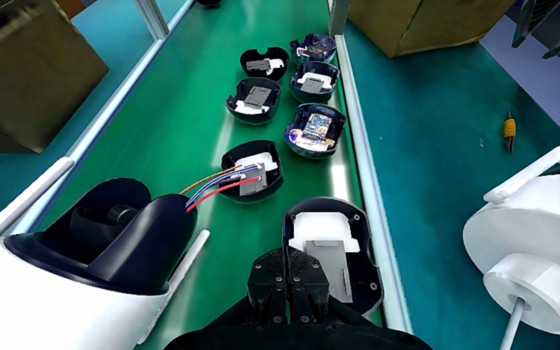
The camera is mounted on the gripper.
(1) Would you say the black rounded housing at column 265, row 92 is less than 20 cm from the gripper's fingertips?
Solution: No
